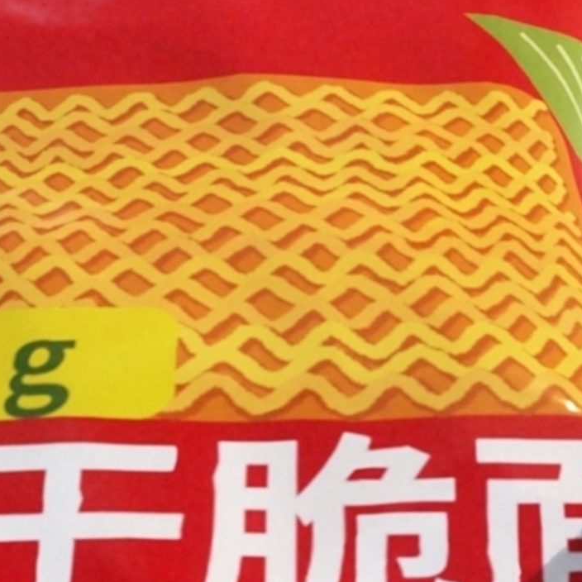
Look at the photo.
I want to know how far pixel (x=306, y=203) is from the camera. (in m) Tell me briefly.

Pixel (x=306, y=203) has a depth from the camera of 0.071 m.

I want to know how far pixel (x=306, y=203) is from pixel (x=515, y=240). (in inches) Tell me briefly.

The real-world distance between pixel (x=306, y=203) and pixel (x=515, y=240) is approximately 0.8 in.

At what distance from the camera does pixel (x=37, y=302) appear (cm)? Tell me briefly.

The estimated depth of pixel (x=37, y=302) from the camera is 6.5 cm.

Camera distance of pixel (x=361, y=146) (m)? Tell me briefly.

Relative to the camera, pixel (x=361, y=146) sits at a depth of 0.076 m.

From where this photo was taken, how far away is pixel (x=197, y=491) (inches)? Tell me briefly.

Pixel (x=197, y=491) appears at a camera distance of 2.4 in.

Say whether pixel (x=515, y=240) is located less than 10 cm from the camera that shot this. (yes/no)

Yes

